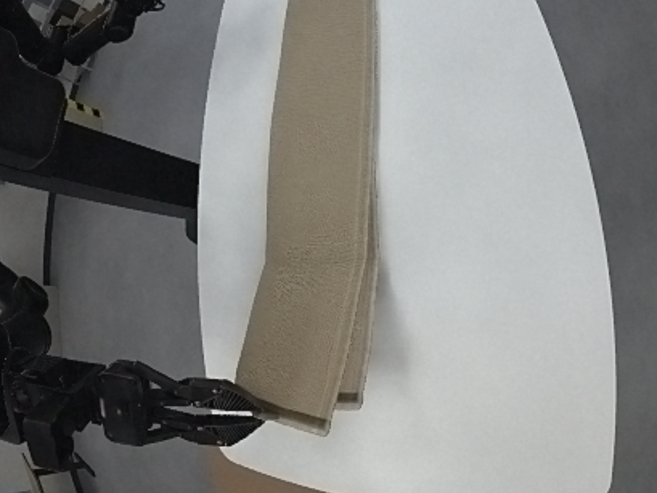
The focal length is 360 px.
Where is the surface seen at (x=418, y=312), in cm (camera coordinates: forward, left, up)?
(38.6, -9.7, -7.4)

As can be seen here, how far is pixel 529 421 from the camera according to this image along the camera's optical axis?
1.012ft

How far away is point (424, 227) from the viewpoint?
1.271 ft

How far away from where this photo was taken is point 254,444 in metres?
0.52

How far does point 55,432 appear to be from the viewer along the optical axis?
242 mm

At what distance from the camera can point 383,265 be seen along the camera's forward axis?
0.41 m

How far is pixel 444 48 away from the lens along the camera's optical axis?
0.38 meters

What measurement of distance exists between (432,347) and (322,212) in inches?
8.32

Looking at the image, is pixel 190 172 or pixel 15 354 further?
pixel 190 172

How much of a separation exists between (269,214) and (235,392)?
0.24 m

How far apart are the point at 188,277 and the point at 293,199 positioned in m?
1.59

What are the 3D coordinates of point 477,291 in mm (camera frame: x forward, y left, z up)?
(351, -153, -50)

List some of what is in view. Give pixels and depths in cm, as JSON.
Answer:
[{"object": "long brown strip", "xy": [336, 273], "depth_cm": 42.7}]

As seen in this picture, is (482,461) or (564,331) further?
(482,461)

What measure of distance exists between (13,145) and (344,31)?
64.7 cm

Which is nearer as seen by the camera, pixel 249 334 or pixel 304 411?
pixel 304 411

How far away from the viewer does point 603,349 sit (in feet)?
0.90

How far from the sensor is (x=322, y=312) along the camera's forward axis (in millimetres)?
411
